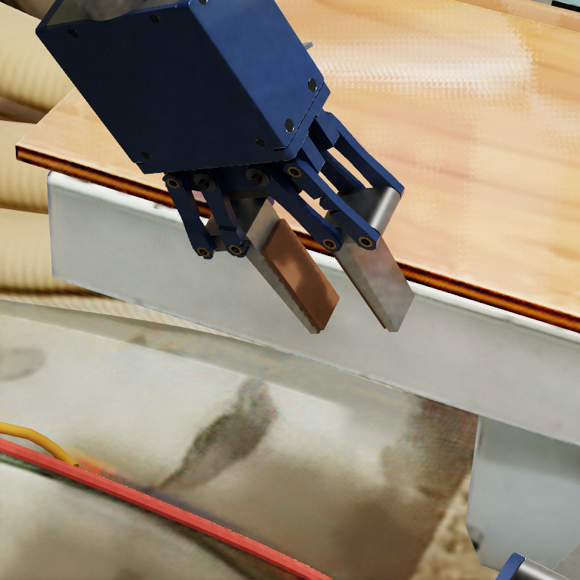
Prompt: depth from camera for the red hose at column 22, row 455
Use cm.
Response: 199.1

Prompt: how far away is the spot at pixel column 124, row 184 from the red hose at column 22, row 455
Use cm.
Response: 119.2

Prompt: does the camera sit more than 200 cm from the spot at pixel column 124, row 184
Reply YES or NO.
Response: NO

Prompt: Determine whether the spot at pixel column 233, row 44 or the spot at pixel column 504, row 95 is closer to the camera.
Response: spot at pixel column 233, row 44

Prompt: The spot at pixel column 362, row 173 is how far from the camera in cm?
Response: 74.4

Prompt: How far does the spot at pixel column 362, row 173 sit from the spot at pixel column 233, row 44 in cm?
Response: 9.5

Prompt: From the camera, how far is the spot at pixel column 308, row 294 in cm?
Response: 80.0

